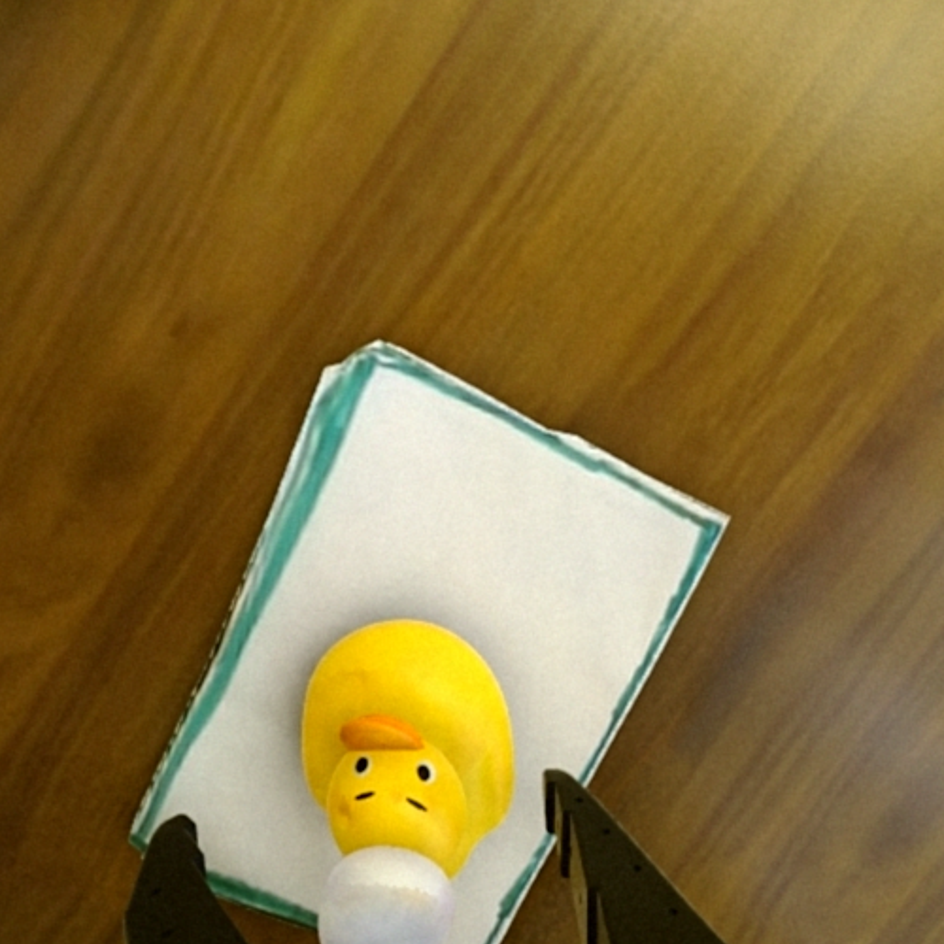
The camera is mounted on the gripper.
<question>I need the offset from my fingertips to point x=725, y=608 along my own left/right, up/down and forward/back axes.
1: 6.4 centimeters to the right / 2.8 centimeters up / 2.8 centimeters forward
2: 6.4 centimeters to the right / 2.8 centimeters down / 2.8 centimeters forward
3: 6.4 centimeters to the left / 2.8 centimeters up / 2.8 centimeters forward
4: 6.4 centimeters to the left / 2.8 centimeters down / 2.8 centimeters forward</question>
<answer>1</answer>
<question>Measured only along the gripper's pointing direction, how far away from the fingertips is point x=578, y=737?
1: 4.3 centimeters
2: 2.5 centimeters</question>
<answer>2</answer>
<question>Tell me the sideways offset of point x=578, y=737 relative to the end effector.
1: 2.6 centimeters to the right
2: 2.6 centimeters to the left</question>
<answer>1</answer>
